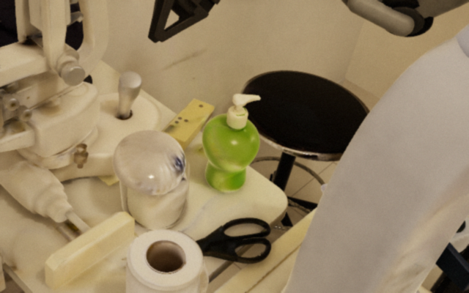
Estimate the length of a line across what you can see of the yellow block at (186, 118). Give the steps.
True size ≈ 4.5 cm
Endpoints: (179, 112), (200, 130)
Size in the image = √((200 − 179)² + (130 − 112)²) = 28 px
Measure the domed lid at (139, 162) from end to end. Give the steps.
True size ≈ 9.3 cm
Endpoints: (112, 162), (185, 162)
Size in the image = 185 − 112 = 73 px
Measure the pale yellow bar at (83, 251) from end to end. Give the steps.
True size ≈ 12.1 cm
Endpoints: (45, 277), (133, 218)
Size in the image = √((133 − 45)² + (277 − 218)²) = 106 px
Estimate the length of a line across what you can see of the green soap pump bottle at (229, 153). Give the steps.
True size ≈ 7.1 cm
Endpoints: (203, 147), (252, 159)
Size in the image = √((252 − 203)² + (159 − 147)²) = 50 px
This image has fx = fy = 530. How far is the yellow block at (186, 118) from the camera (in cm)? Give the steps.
Distance = focal length × true size ÷ size in the image = 530 × 4.5 ÷ 28 = 85.2 cm
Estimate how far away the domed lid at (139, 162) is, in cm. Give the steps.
Distance = focal length × true size ÷ size in the image = 530 × 9.3 ÷ 73 = 67.5 cm
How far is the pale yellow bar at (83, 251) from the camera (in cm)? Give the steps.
Distance = focal length × true size ÷ size in the image = 530 × 12.1 ÷ 106 = 60.5 cm
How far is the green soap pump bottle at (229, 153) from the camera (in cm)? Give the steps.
Distance = focal length × true size ÷ size in the image = 530 × 7.1 ÷ 50 = 75.3 cm
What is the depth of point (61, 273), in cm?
59.5
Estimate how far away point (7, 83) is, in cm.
57.5
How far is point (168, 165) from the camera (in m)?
0.654
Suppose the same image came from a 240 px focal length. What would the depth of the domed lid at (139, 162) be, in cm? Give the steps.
Distance = focal length × true size ÷ size in the image = 240 × 9.3 ÷ 73 = 30.6 cm
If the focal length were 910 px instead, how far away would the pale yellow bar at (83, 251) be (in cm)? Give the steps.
Distance = focal length × true size ÷ size in the image = 910 × 12.1 ÷ 106 = 103.9 cm
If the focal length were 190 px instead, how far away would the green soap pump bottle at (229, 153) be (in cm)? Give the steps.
Distance = focal length × true size ÷ size in the image = 190 × 7.1 ÷ 50 = 27.0 cm
